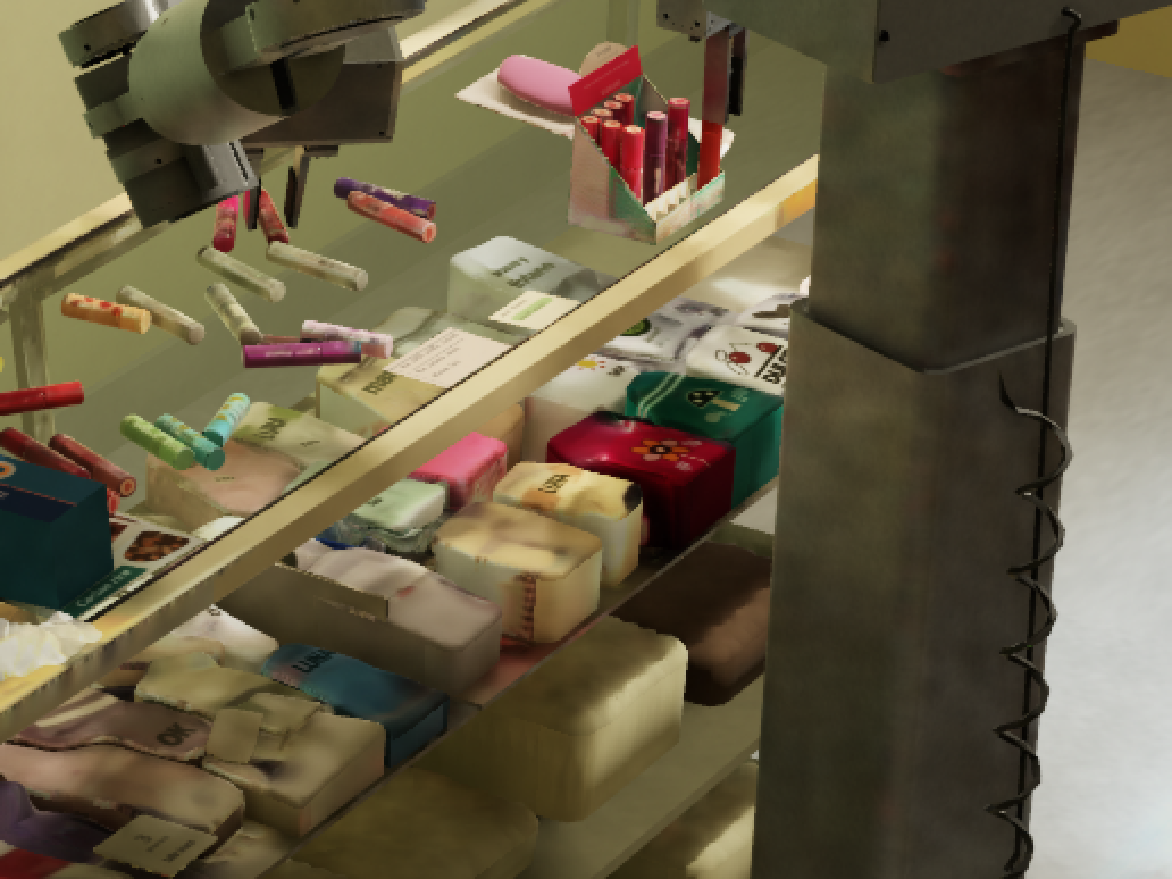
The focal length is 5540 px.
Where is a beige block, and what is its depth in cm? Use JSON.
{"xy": [298, 782], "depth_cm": 394.5}
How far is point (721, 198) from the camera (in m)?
4.394
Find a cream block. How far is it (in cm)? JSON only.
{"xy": [507, 573], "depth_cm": 422.6}
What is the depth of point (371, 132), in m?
4.204
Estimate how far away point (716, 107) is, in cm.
434.0
